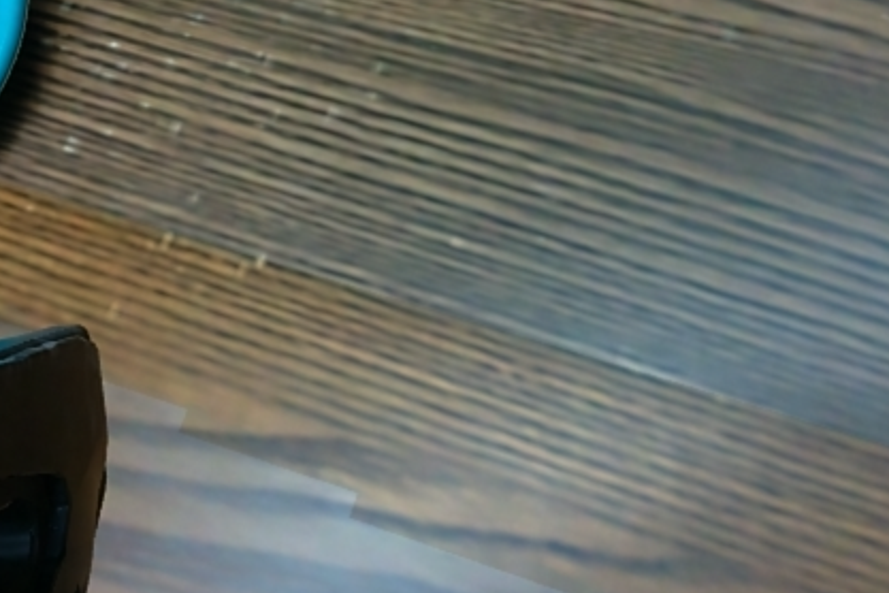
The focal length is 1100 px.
How far does the spot at pixel (800, 94) sit to either side of the jaws? right 2.9 inches
Are the gripper fingertips closer than 11 inches to the spot at pixel (369, 218)? Return a boolean. true
Relative to my fingertips, how far to the side is the spot at pixel (163, 97)? left 2.7 inches
Would the spot at pixel (163, 97) remain out ahead of the end effector after it moves 4 inches forward? Return a boolean. true
